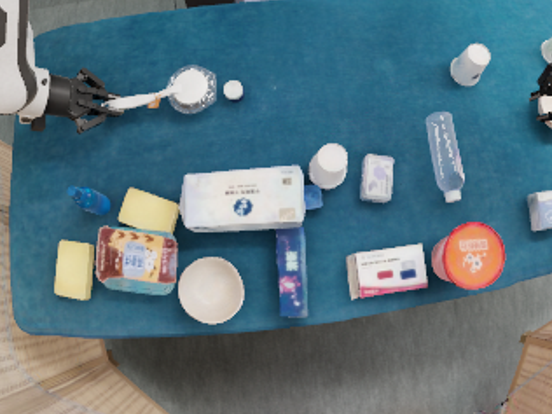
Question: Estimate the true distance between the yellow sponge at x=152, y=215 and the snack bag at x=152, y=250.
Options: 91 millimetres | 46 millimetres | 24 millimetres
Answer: 91 millimetres

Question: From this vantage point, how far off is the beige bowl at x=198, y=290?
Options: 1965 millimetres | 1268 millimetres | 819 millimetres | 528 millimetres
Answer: 819 millimetres

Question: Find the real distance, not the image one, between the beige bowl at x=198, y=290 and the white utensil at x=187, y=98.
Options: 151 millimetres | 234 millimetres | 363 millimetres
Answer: 363 millimetres

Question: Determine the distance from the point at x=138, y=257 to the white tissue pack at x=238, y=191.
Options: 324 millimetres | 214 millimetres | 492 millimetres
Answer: 214 millimetres

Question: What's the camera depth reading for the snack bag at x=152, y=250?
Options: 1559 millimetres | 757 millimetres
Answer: 757 millimetres

